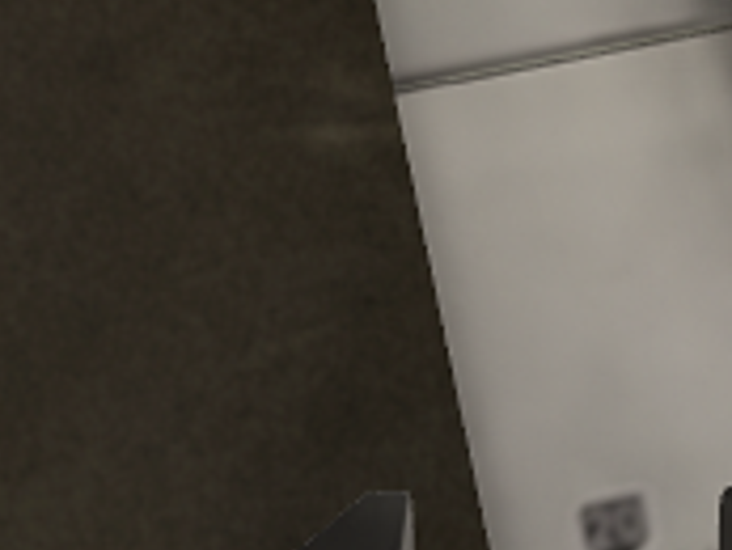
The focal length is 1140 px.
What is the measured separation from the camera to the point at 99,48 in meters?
0.198

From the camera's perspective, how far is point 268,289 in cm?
19.6

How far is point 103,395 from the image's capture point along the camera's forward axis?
19.6cm

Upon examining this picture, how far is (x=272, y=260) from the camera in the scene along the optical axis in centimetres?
19.6

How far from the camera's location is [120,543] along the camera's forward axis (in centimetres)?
19.5

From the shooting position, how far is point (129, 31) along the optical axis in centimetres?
19.8

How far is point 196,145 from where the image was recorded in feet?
0.646

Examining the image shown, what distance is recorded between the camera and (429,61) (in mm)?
198

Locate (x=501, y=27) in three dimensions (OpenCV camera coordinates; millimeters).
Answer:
(24, -44, 198)

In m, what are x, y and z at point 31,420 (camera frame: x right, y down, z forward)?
(-0.055, 0.024, 0.196)

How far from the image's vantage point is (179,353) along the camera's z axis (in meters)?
0.196
